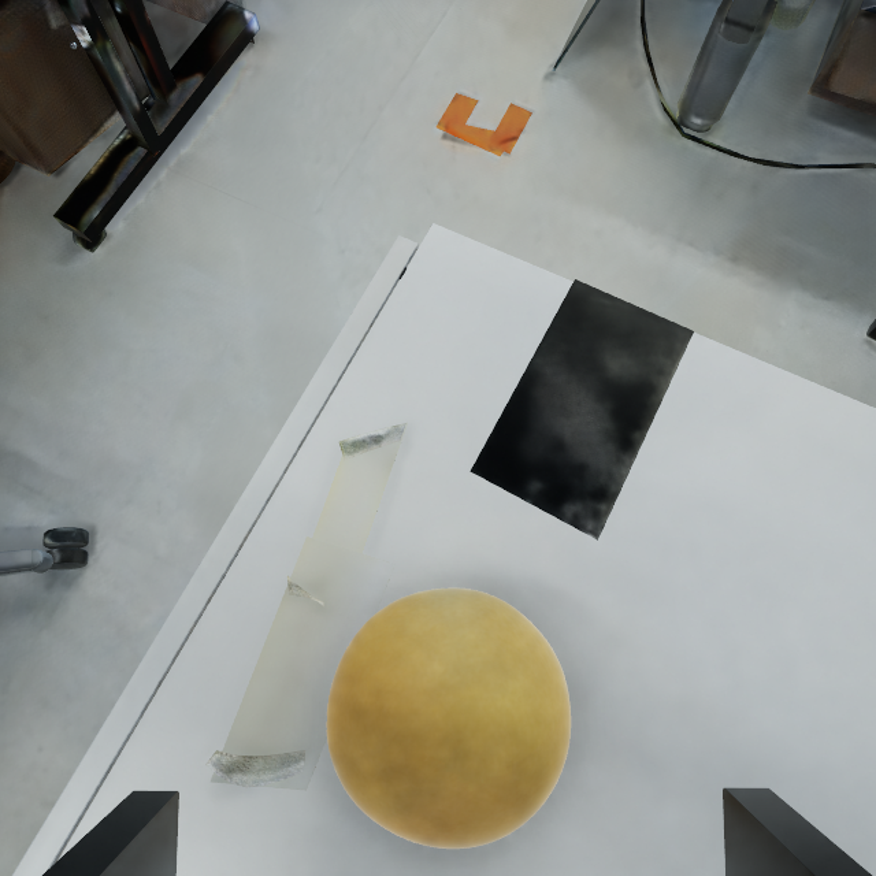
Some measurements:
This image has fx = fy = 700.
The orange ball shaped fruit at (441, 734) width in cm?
6.0cm
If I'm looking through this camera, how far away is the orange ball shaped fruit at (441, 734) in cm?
15.7cm
